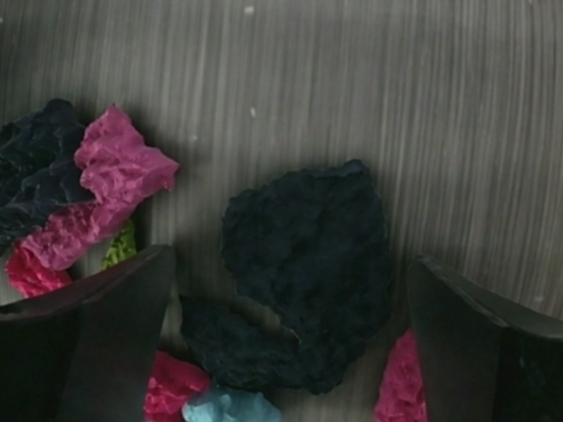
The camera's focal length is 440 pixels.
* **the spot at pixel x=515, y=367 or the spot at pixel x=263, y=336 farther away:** The spot at pixel x=263, y=336.
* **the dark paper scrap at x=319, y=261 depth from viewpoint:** 0.140 metres.
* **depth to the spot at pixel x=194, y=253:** 0.156 metres.
